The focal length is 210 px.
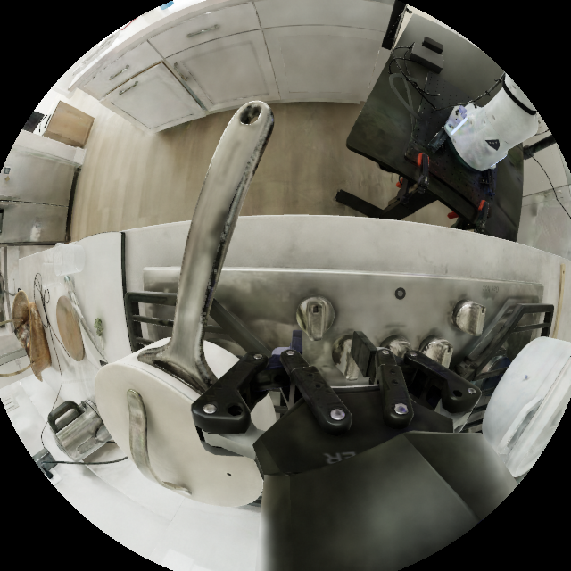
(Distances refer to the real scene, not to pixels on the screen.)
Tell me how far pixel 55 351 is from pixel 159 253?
0.679 metres

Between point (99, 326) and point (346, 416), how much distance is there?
0.462 m

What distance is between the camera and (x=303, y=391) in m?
0.082

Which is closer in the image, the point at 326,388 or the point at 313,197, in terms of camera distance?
the point at 326,388

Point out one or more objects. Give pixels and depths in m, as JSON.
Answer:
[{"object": "steel electric kettle", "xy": [88, 420], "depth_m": 0.321}, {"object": "cream pot", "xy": [171, 357], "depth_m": 0.130}, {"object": "hob grate", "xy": [508, 325], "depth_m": 0.186}, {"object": "hob knob", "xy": [310, 318], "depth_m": 0.212}, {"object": "light blue lidded pot", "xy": [493, 400], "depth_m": 0.177}]

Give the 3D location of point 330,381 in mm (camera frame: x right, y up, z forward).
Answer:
(62, -131, 264)

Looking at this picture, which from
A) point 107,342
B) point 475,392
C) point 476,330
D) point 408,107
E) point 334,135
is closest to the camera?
point 475,392

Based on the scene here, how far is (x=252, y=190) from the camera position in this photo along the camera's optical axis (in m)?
1.181

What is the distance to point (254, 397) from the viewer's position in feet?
0.356

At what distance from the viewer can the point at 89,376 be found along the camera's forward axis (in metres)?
0.364

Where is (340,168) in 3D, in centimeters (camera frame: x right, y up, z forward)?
(32.7, 70.0, 109.8)

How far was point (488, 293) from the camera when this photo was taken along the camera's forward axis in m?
0.218

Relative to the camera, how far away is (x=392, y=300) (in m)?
0.242

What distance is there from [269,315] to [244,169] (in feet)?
0.648

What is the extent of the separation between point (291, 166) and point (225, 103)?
63.8 centimetres

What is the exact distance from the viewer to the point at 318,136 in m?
1.089

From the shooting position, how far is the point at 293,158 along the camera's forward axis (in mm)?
1126

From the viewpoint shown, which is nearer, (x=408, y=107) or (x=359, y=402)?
(x=359, y=402)
